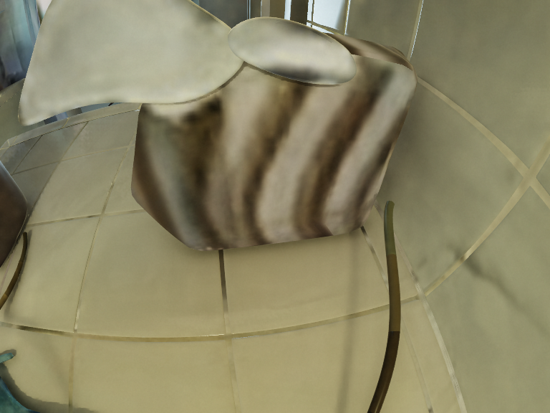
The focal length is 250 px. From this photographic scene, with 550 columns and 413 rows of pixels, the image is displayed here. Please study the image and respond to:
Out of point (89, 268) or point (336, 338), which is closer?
point (336, 338)

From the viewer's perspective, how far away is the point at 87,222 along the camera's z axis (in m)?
0.184

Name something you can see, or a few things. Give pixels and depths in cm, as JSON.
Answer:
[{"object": "striped block", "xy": [311, 168], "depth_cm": 13.2}]

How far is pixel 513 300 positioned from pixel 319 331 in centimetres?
11.0

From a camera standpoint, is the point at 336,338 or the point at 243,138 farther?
the point at 336,338

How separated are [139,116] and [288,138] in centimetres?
6.8

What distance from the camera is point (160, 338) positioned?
129 millimetres

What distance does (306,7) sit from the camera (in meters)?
0.312

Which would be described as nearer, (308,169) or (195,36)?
(195,36)

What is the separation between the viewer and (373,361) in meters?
0.124

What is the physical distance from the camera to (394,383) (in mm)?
113

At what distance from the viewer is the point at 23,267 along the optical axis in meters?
0.145

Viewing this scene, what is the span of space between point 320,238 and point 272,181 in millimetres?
72

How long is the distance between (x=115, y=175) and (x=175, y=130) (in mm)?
176

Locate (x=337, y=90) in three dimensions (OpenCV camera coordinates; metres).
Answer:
(0.027, -0.050, 0.101)

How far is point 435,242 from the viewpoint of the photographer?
138mm

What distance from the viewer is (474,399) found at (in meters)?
0.086

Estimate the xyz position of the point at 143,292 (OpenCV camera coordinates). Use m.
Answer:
(-0.088, 0.058, 0.148)
